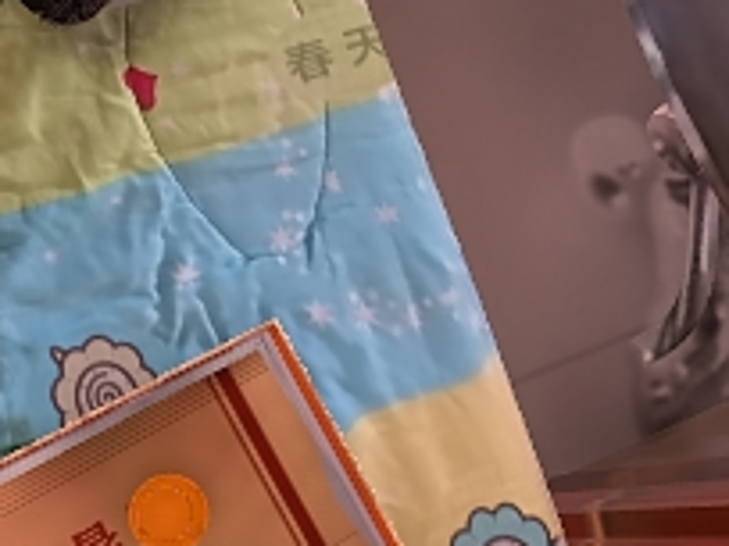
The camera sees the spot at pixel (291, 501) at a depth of 498 mm.
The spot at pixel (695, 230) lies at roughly 1066 mm from the camera.
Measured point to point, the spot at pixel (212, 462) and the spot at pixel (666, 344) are 648 mm apart.
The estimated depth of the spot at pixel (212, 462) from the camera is 492 mm.
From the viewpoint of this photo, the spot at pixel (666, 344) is 1058 mm away.
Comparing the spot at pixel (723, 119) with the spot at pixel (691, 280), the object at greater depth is the spot at pixel (691, 280).
